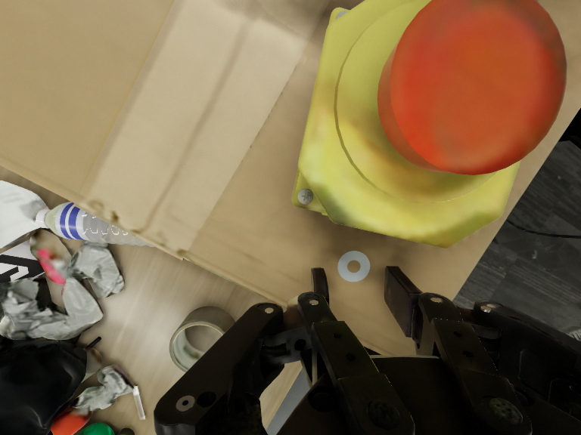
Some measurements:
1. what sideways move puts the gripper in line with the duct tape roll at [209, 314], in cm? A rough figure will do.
16 centimeters to the left
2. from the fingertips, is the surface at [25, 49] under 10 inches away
Yes
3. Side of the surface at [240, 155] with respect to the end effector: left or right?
Left
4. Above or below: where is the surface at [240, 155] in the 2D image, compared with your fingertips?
Above
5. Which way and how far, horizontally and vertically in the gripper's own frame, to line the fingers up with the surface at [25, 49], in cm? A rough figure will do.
18 centimeters to the left, 13 centimeters up
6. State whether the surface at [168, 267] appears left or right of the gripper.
Left
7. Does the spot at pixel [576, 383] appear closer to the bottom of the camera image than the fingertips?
Yes
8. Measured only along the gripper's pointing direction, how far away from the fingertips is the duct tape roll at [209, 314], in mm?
229 millimeters
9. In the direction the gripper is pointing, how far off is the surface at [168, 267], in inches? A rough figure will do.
10 inches
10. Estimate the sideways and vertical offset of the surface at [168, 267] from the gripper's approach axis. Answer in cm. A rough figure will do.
22 centimeters to the left, 10 centimeters down
